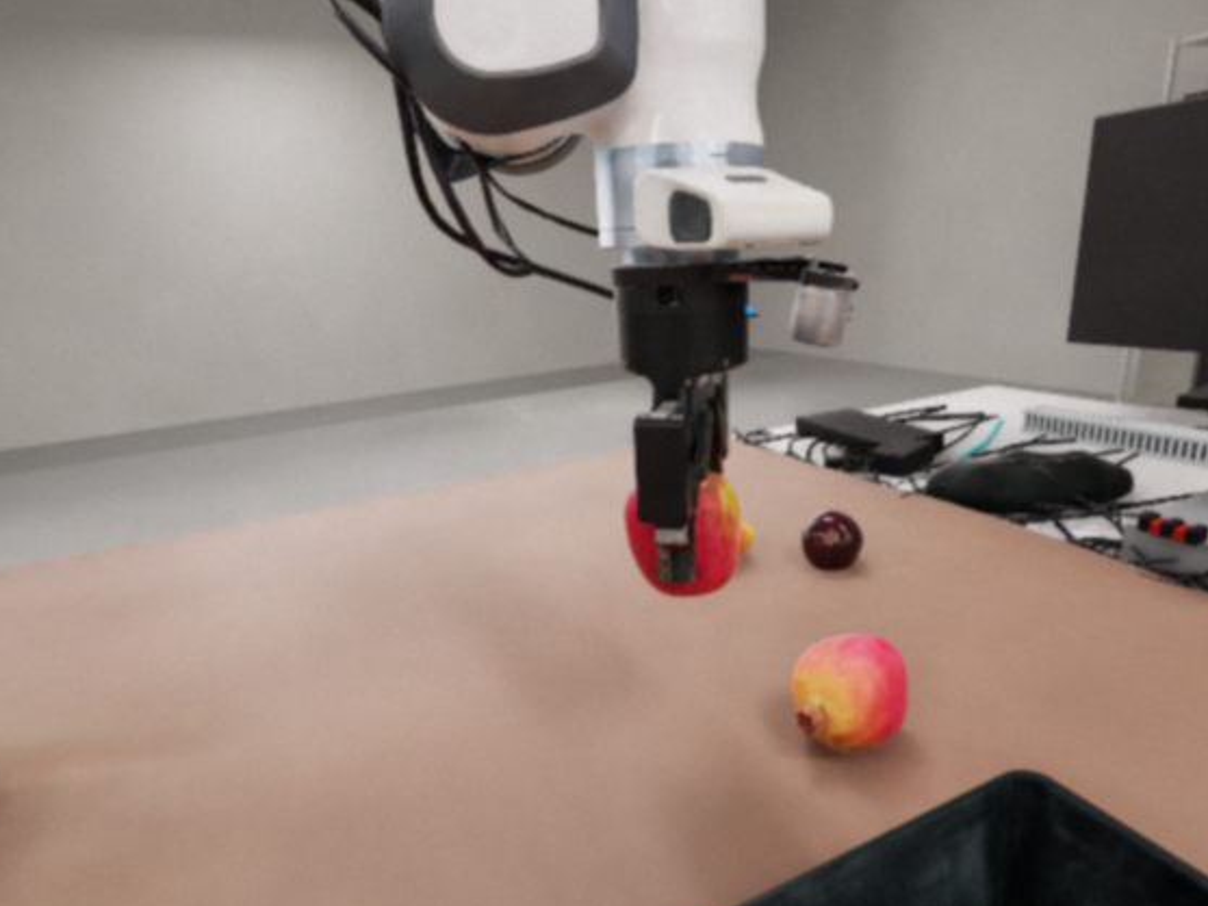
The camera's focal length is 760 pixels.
The width of the pink red fruit near (859, 709) is 7.5 centimeters.
A straight line from the black pouch near (996, 473) to the dark purple plum near (838, 551) would be 30.6 centimeters long.
Checking the pink red fruit near (859, 709) against the dark purple plum near (838, 551), the one with less depth is the pink red fruit.
